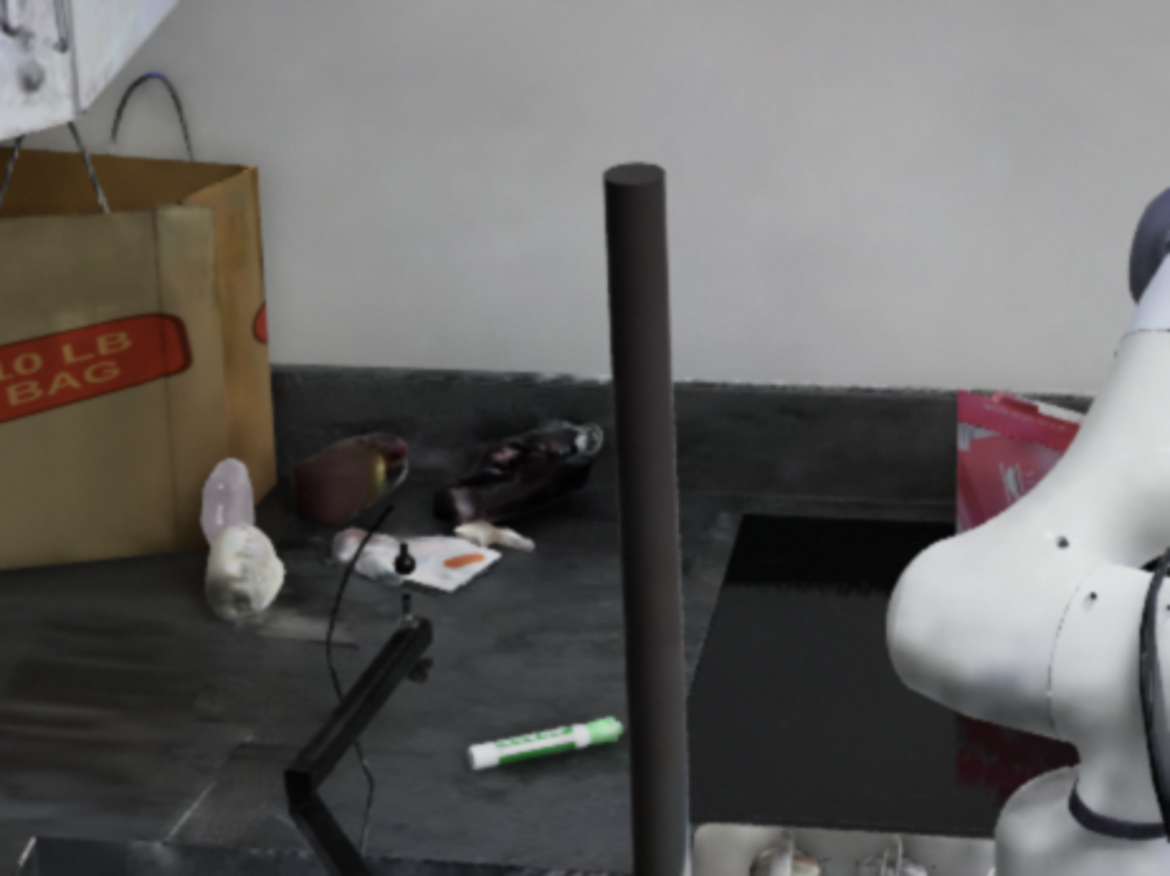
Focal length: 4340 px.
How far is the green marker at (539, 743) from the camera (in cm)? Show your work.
Real size: about 9.6 cm
Opposite edges: (469, 758), (587, 734)
Apparent size = sqrt((587 - 469)^2 + (758 - 734)^2) = 120 px
Distance = focal length * real size / apparent size = 4340 * 9.6 / 120 = 347.2 cm
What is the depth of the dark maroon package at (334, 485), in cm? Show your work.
Real size: about 11.4 cm
Opposite edges: (294, 509), (407, 443)
Apparent size = sqrt((407 - 294)^2 + (509 - 443)^2) = 131 px
Distance = focal length * real size / apparent size = 4340 * 11.4 / 131 = 377.7 cm
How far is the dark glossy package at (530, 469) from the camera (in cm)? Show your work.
Real size: about 15.3 cm
Opposite edges: (433, 502), (599, 447)
Apparent size = sqrt((599 - 433)^2 + (502 - 447)^2) = 175 px
Distance = focal length * real size / apparent size = 4340 * 15.3 / 175 = 379.4 cm
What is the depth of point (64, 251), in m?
3.55
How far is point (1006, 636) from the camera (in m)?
2.58
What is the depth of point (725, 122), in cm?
358.8
